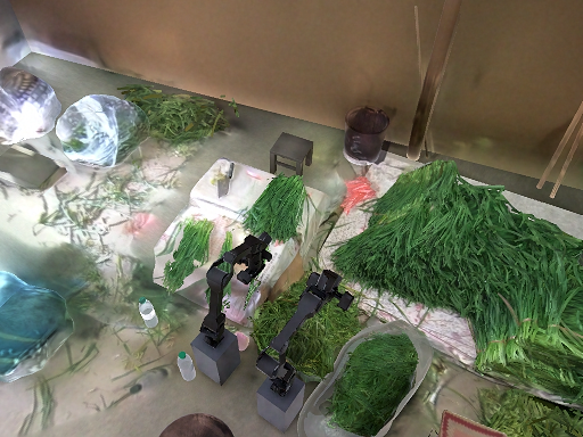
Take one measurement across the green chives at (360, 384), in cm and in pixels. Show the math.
Real span ≈ 35.1 cm
Endpoints: (333, 366), (400, 411)
Span in the image = √((400 - 333)² + (411 - 366)²) = 81 px
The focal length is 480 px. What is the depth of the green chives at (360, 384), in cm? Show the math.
Depth = focal length · real span / span in the image = 480 · 35.1 / 81 = 208.0 cm
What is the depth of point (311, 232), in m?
2.510
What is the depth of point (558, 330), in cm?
206.5
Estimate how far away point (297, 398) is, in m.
1.931
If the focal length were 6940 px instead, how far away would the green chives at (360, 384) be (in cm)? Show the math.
Depth = focal length · real span / span in the image = 6940 · 35.1 / 81 = 3007.3 cm
